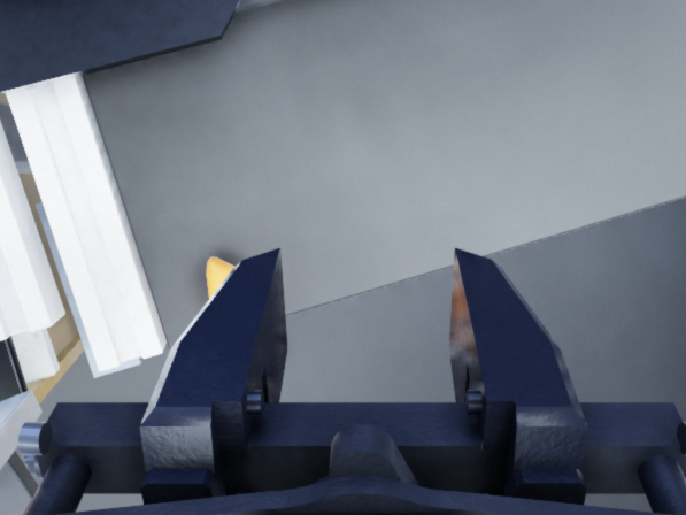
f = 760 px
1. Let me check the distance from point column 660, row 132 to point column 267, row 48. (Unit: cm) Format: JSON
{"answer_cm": 13.5}
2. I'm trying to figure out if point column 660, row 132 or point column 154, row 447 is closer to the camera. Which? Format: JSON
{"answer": "point column 154, row 447"}
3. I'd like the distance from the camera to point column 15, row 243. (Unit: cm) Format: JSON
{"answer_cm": 23.1}
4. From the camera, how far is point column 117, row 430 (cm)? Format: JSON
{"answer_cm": 12.0}
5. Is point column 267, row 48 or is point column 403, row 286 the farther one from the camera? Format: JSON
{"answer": "point column 403, row 286"}
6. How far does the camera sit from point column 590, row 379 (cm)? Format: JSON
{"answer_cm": 121.4}
